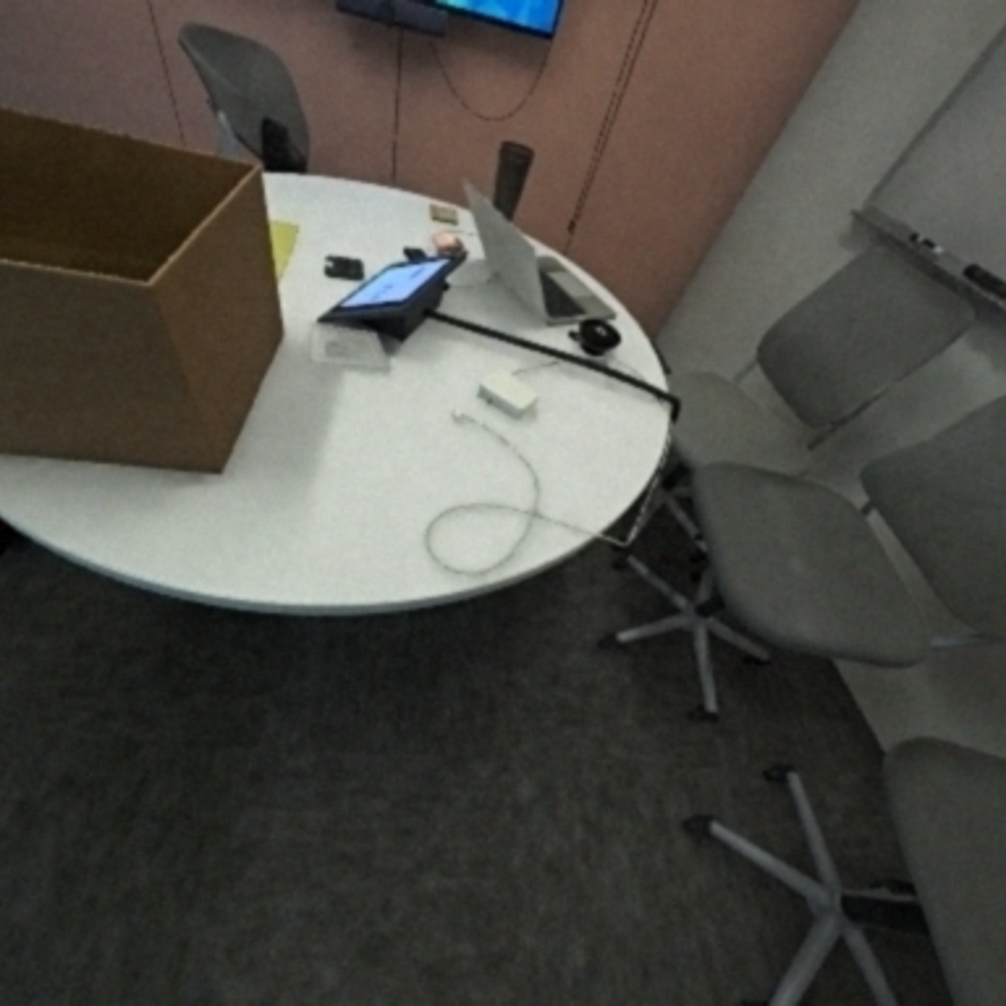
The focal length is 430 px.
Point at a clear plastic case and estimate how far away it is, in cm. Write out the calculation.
Pixel: (323, 354)
Endpoints: (309, 343), (384, 352)
Apparent size = √((384 - 309)² + (352 - 343)²) = 76 px
Physical size ≈ 13.4 cm
Distance from the camera = focal length · physical size / apparent size = 430 · 13.4 / 76 = 75.8 cm
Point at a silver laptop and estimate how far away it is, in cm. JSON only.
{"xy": [567, 297], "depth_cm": 107.4}
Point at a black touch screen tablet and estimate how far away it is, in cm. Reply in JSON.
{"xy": [409, 297], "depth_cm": 76.9}
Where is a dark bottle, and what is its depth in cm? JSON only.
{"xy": [506, 200], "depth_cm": 115.2}
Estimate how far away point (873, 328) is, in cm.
120.8
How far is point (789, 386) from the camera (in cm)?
136.8
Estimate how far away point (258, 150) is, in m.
1.447
